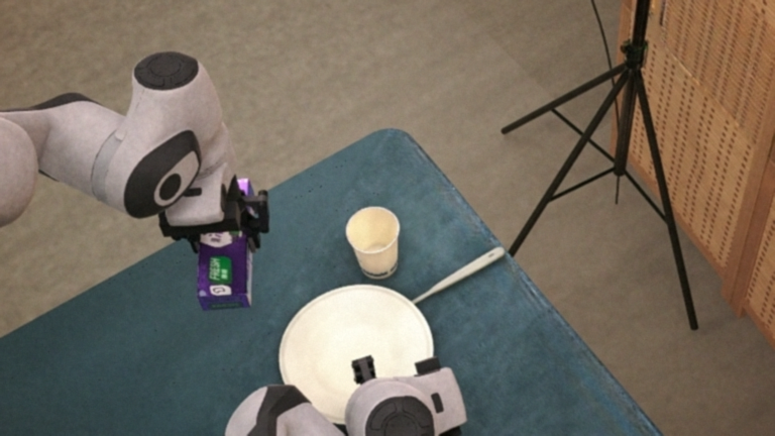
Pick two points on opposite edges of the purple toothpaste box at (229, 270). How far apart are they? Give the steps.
Real size: about 6.9 cm
Opposite edges: (197, 270), (252, 270)
Size in the image = 252 - 197 = 55 px
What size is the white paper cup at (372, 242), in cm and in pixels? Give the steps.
Real size: about 10.2 cm
Opposite edges: (372, 207), (372, 278)
Size in the image = 278 - 207 = 71 px
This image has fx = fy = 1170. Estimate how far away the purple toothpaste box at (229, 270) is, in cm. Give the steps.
Distance from the camera = focal length * real size / size in the image = 1170 * 6.9 / 55 = 146.8 cm
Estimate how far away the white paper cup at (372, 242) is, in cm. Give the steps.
Distance from the camera = focal length * real size / size in the image = 1170 * 10.2 / 71 = 168.1 cm
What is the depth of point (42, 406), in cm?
157.5
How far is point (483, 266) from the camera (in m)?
1.64
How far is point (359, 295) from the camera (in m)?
1.61
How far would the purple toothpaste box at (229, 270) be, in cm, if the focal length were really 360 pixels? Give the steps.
Distance from the camera = focal length * real size / size in the image = 360 * 6.9 / 55 = 45.2 cm
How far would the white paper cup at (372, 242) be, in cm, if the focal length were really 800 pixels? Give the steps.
Distance from the camera = focal length * real size / size in the image = 800 * 10.2 / 71 = 114.9 cm
